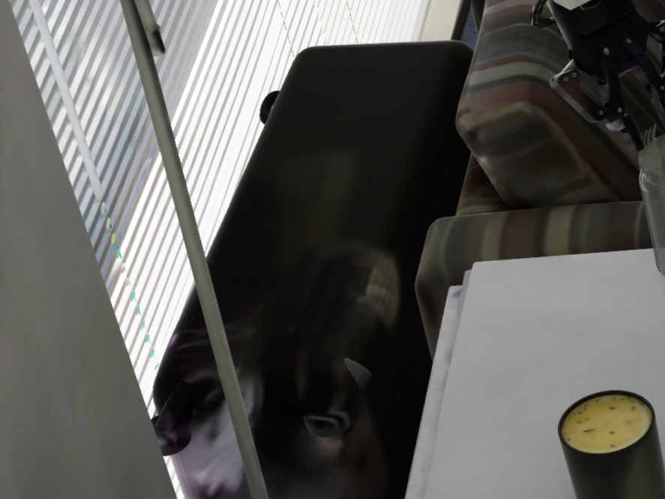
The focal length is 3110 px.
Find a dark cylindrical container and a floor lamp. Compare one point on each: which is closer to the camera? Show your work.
Dark cylindrical container: at (606, 430), depth ~ 280.6 cm
Floor lamp: at (139, 19), depth ~ 250.1 cm
Compare the depths: 250.1 < 280.6
Closer to the camera: floor lamp
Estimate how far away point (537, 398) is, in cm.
301.3
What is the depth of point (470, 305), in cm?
315.1
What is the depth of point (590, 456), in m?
2.77
